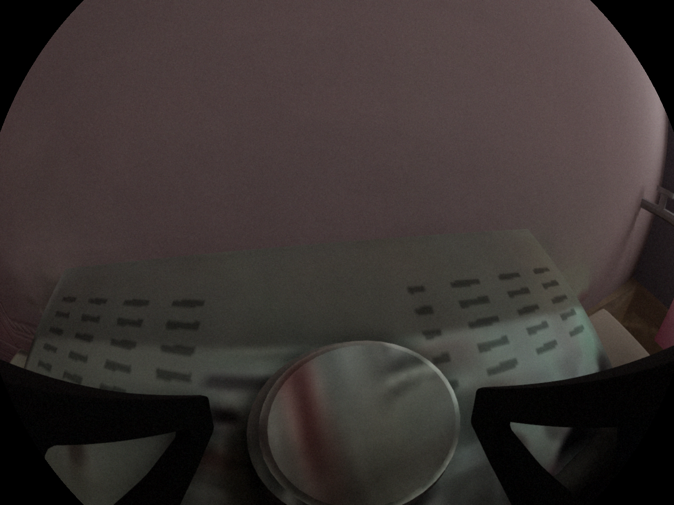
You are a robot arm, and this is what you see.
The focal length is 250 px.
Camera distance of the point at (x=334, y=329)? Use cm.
10.1cm

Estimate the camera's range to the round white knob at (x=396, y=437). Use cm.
4.7cm

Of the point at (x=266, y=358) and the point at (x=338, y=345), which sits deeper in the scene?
The point at (x=266, y=358)

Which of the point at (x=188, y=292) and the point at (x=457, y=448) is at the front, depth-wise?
The point at (x=457, y=448)

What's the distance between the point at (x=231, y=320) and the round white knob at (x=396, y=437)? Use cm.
8.3cm

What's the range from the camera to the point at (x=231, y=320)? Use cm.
10.1cm

